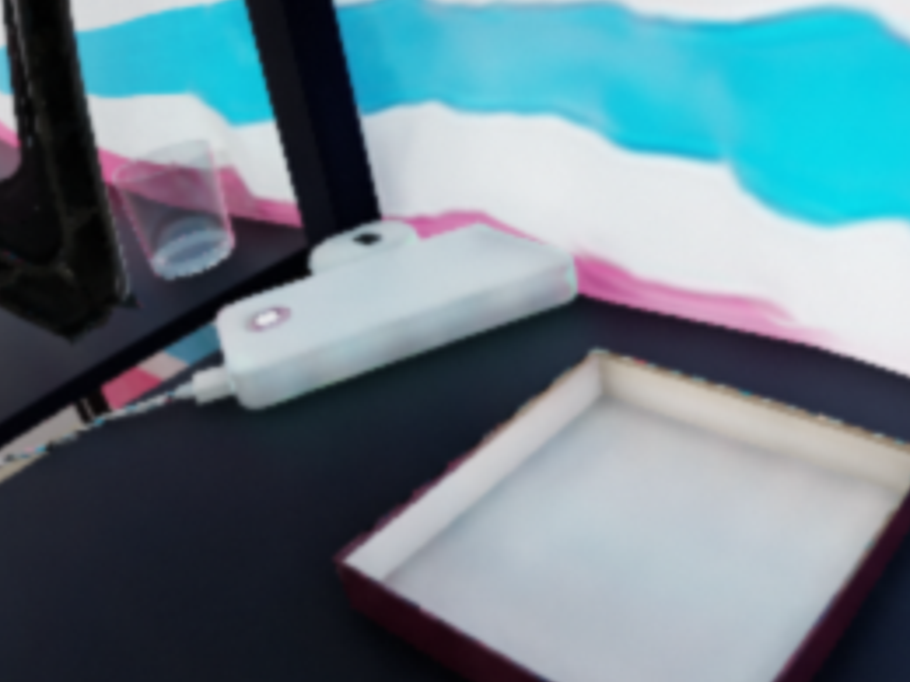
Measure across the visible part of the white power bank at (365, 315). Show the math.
Real size ≈ 14.9 cm
Opposite edges: (224, 363), (562, 250)
Size in the image = √((562 - 224)² + (363 - 250)²) = 356 px
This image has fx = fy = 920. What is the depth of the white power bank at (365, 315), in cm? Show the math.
Depth = focal length · real size / size in the image = 920 · 14.9 / 356 = 38.5 cm
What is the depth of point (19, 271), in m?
0.13
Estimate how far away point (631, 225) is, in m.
0.35
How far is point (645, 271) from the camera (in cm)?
36.2
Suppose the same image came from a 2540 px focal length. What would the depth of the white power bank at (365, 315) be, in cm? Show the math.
Depth = focal length · real size / size in the image = 2540 · 14.9 / 356 = 106.3 cm
